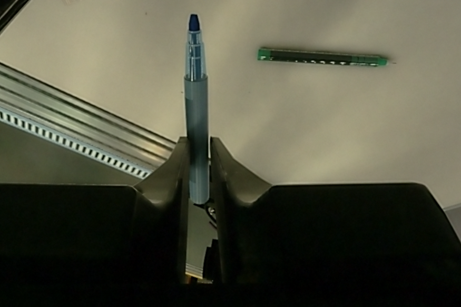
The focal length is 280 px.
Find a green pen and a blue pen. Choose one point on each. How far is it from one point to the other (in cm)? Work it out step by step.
Green pen: pixel (354, 59), depth: about 25.3 cm
Blue pen: pixel (196, 50), depth: about 11.5 cm
Offset across the image: about 14.7 cm
Depth offset = 25.3 - 11.5 = 13.8 cm
Distance = sqrt(offset across the image^2 + depth offset^2) = sqrt(14.7^2 + 13.8^2) = 20.2 cm
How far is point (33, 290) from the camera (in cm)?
2.8
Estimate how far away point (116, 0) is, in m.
0.260
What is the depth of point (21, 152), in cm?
50.8
